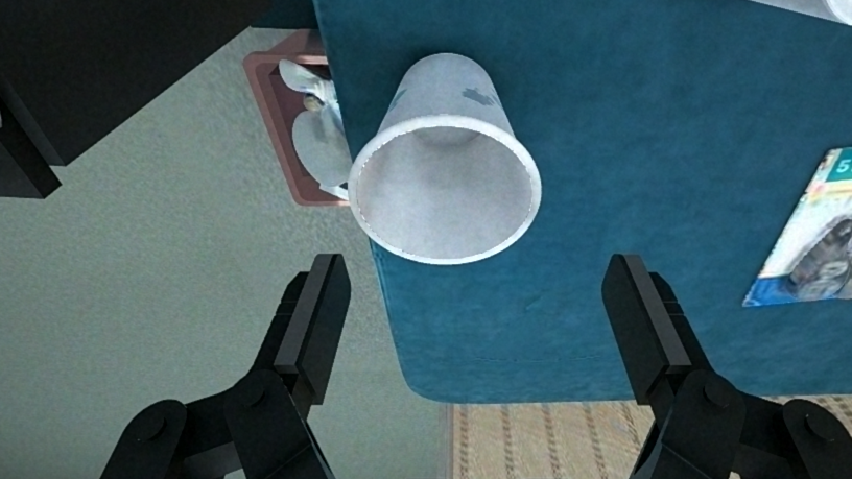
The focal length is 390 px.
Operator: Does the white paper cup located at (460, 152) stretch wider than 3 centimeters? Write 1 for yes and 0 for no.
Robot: 1
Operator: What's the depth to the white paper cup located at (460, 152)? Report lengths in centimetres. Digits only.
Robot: 22.1
